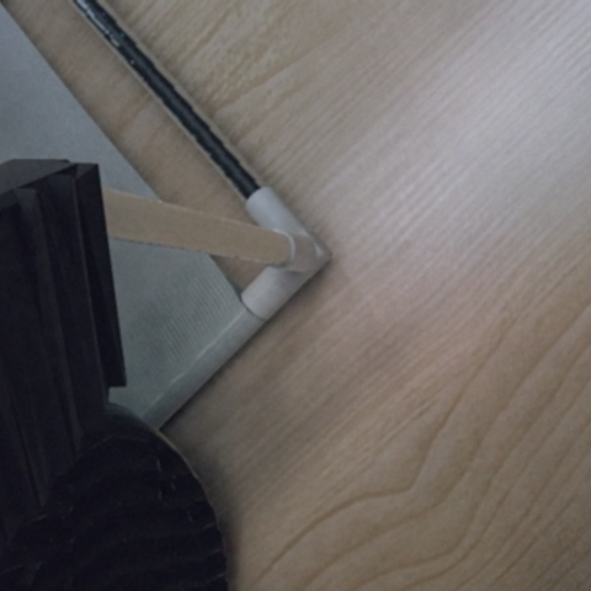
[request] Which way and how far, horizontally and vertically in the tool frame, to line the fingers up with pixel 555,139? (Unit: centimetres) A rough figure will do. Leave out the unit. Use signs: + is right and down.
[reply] +5, +1
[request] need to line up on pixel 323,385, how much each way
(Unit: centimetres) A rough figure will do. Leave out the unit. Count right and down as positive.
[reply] -3, +9
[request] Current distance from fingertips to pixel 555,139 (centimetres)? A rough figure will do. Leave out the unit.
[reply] 15
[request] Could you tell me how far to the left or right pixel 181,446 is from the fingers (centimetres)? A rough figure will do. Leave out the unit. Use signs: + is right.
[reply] -8
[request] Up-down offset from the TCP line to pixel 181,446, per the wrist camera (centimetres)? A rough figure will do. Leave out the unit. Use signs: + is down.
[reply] +12
